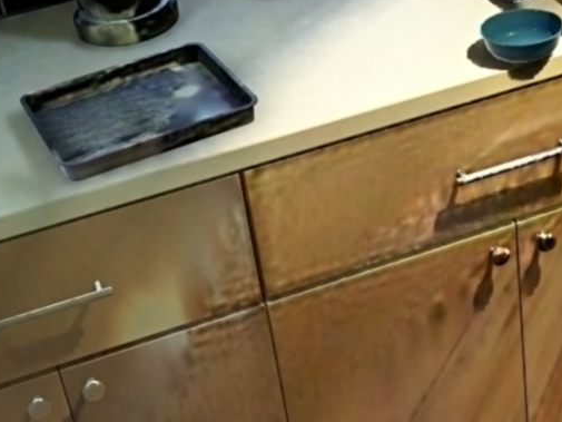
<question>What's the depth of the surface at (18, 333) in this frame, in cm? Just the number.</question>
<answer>169</answer>
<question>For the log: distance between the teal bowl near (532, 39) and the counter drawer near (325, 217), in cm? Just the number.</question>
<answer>39</answer>
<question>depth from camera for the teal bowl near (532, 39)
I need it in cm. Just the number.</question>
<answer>178</answer>
